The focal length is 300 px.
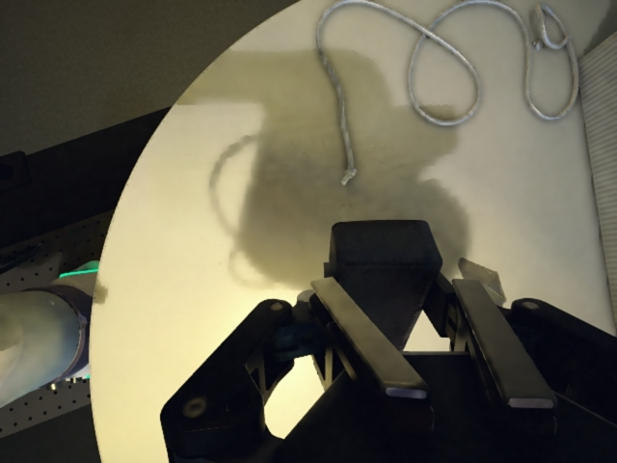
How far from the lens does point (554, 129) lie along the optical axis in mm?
363

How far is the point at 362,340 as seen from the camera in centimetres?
8.1

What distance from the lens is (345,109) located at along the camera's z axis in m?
0.362

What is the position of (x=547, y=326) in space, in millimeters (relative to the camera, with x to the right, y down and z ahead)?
(81, 32, 102)

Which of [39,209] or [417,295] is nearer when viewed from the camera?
[417,295]

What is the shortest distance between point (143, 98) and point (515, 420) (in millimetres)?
1830

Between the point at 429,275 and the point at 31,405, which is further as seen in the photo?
the point at 31,405

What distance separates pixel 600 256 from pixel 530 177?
0.118 m

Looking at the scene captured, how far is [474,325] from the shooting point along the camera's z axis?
0.088m

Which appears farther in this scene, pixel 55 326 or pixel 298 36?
pixel 298 36

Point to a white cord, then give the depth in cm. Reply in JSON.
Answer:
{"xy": [576, 72], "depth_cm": 36.4}

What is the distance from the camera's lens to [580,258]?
347 mm

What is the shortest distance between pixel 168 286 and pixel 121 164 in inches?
13.63

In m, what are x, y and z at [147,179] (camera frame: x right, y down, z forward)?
(-0.189, -0.060, 0.351)

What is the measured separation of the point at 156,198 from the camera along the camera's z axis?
349mm

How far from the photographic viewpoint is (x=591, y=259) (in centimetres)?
34.7

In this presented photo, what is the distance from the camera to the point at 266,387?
105 millimetres

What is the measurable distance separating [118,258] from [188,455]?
0.333 m
